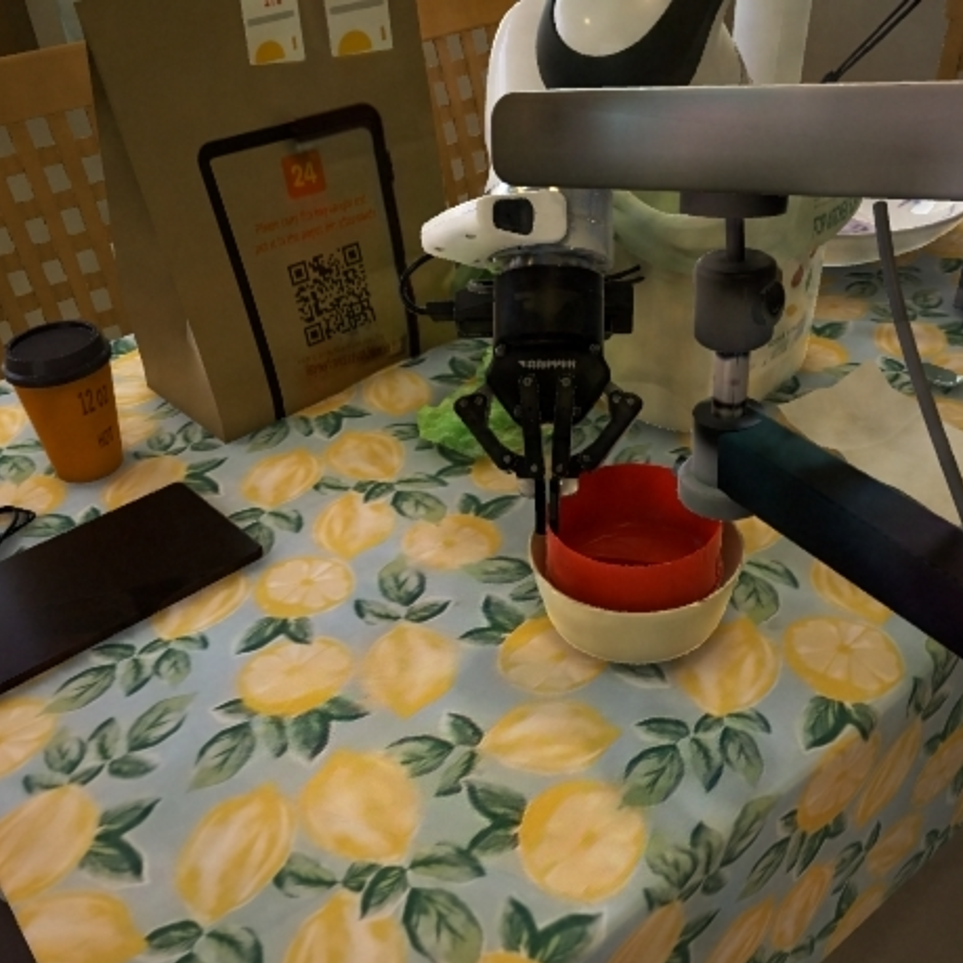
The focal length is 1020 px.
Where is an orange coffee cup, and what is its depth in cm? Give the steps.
Position in the image: (89, 445)
Edge pixels: (38, 325), (116, 469)
Span in pixels = √((116 - 38)² + (469 - 325)²) = 164 px
True span ≈ 14.2 cm
Distance from the camera = focal length · true span / span in pixels = 1020 · 14.2 / 164 = 88.3 cm
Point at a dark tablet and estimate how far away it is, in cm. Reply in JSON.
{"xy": [51, 607], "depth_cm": 77.6}
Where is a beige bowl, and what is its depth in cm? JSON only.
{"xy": [640, 636], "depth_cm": 65.7}
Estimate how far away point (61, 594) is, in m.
0.788
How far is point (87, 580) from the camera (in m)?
0.800
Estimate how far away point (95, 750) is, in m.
0.669
